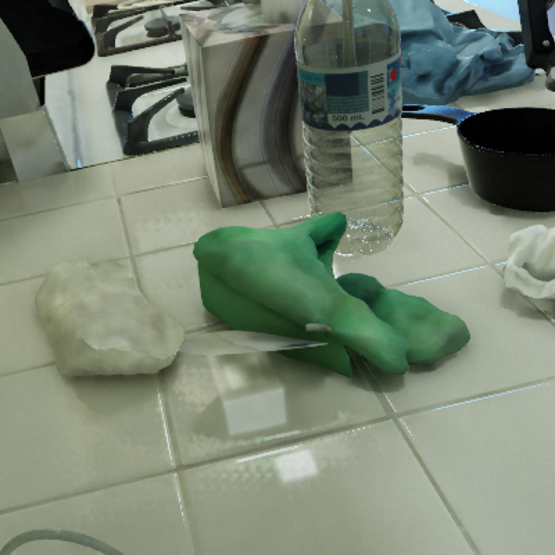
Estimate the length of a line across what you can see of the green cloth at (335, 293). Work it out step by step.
True size ≈ 14.1 cm
Endpoints: (198, 273), (438, 308)
Apparent size = √((438 − 198)² + (308 − 273)²) = 243 px
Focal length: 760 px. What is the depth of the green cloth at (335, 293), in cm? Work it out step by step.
Depth = focal length × true size ÷ apparent size = 760 × 14.1 ÷ 243 = 44.1 cm
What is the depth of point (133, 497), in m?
0.358
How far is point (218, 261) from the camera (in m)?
0.449
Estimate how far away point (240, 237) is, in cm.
46.3
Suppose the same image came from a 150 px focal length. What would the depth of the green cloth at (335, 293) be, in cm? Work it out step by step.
Depth = focal length × true size ÷ apparent size = 150 × 14.1 ÷ 243 = 8.7 cm
